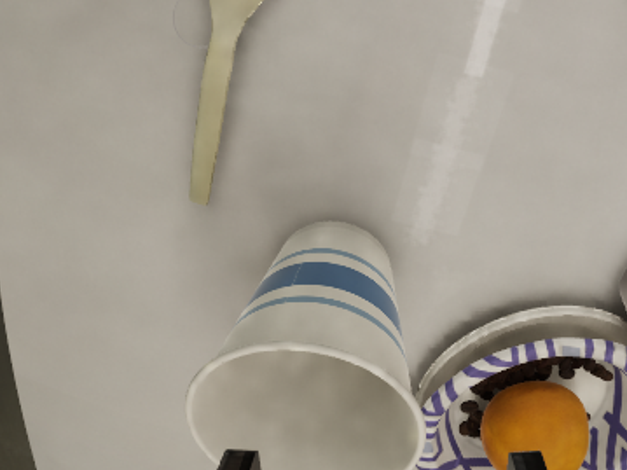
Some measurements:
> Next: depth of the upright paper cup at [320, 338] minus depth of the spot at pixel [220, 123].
-2.9 inches.
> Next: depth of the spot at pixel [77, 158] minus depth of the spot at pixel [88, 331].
-2.4 inches.
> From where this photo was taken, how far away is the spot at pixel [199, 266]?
12.4 inches.
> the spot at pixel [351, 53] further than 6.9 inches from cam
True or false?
True.
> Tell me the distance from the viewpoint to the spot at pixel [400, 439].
8.7 inches.
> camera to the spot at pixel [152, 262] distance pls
12.5 inches.
